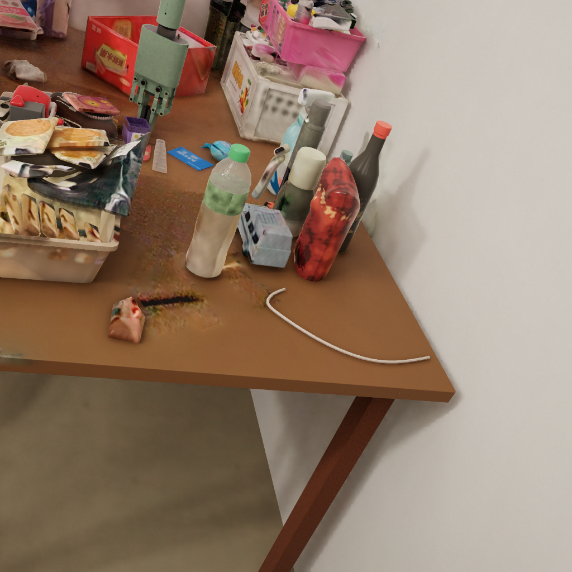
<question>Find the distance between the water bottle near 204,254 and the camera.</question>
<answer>1.020 metres</answer>
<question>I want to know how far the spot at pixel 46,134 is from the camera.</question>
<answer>0.999 metres</answer>
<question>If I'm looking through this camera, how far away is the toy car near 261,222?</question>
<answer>1.101 metres</answer>
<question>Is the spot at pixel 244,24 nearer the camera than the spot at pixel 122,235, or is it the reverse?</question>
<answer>the spot at pixel 122,235</answer>
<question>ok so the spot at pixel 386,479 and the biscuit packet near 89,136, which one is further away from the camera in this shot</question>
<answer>the spot at pixel 386,479</answer>
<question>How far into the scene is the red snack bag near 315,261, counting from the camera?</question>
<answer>1.125 metres</answer>
